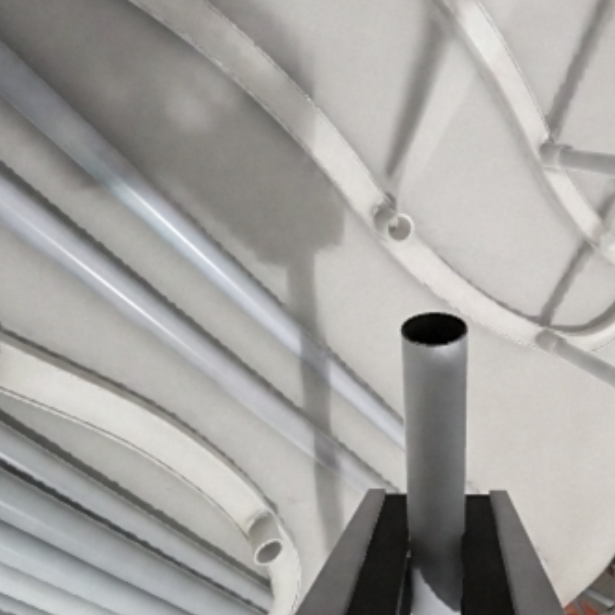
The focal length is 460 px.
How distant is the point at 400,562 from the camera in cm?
8.9

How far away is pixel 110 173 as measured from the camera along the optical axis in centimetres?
18.7

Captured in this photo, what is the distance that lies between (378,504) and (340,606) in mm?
36

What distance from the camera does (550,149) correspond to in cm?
22.0

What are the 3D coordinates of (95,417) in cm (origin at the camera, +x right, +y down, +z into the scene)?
(-7.1, 3.7, 22.8)

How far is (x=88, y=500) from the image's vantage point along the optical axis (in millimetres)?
234

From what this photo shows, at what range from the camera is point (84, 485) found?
0.23 m

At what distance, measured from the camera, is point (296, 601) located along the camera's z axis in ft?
0.97

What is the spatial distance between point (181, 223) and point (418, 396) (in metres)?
0.14

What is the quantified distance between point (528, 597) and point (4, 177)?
19.3 cm

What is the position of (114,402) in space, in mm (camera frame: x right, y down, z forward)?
(-65, 32, 227)

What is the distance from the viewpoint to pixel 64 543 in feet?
0.74

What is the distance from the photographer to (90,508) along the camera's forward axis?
0.772 ft
